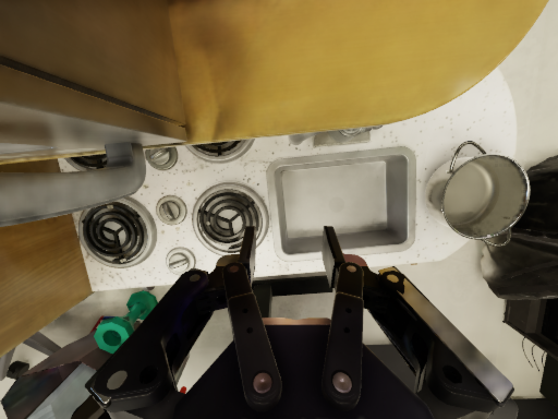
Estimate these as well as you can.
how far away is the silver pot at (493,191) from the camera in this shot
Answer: About 42.0 centimetres.
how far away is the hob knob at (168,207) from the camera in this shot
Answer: About 41.8 centimetres.
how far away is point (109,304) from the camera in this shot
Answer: About 110.1 centimetres.
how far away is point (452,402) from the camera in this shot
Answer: About 8.1 centimetres.
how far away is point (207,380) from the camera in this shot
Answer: About 8.4 centimetres.
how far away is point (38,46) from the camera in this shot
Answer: About 6.9 centimetres.
